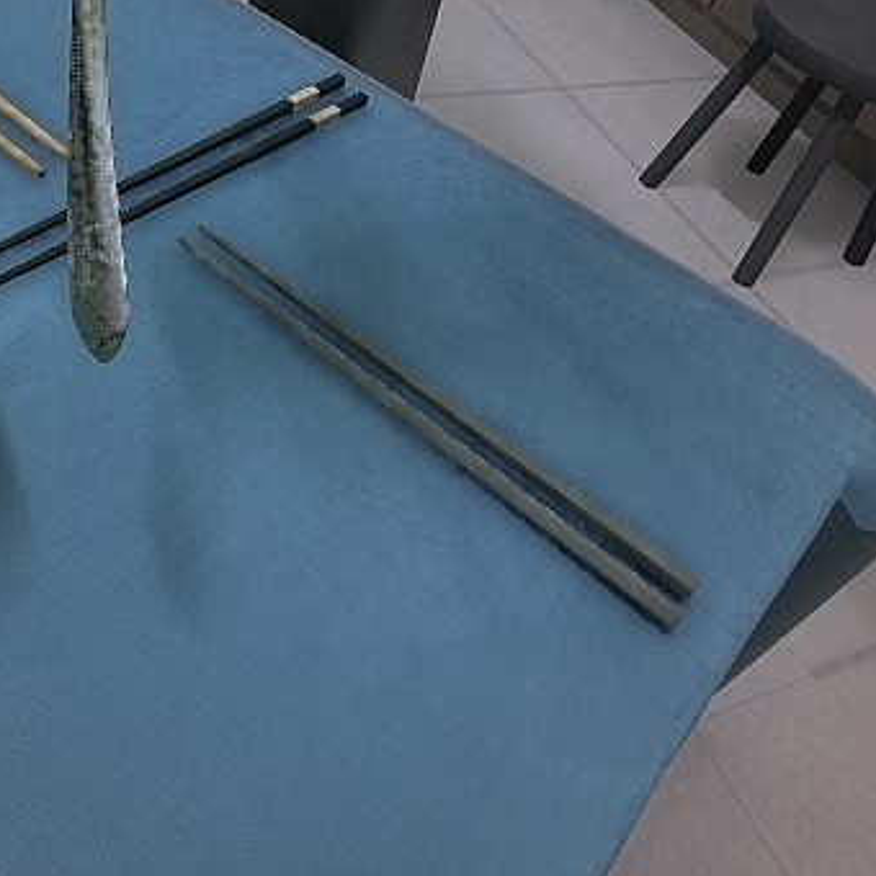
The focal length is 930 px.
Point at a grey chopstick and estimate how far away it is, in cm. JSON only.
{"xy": [660, 565], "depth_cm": 31.8}
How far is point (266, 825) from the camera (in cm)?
24.7
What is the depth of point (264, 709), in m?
0.268
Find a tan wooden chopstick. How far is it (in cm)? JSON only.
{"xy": [29, 163], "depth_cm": 41.1}
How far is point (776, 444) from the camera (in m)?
0.378
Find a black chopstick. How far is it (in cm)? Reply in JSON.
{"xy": [233, 163], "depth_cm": 43.6}
